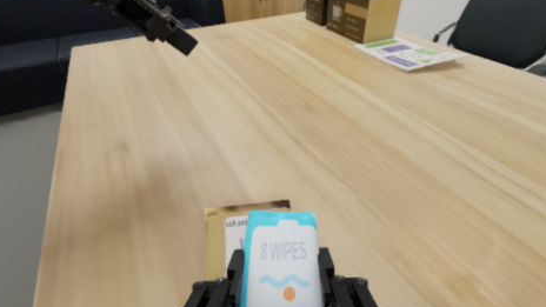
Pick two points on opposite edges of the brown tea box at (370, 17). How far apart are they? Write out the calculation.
Actual span ≈ 17.5 cm
Endpoints: (327, 14), (397, 20)
Apparent span = sqrt((397 - 327)^2 + (20 - 14)^2) = 70 px
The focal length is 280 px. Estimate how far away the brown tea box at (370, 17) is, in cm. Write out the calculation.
Depth = focal length * actual span / apparent span = 280 * 17.5 / 70 = 70.0 cm
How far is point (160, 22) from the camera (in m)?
0.187
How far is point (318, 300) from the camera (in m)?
0.136
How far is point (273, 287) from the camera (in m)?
0.141
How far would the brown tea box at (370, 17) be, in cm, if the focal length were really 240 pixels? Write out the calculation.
Depth = focal length * actual span / apparent span = 240 * 17.5 / 70 = 60.0 cm
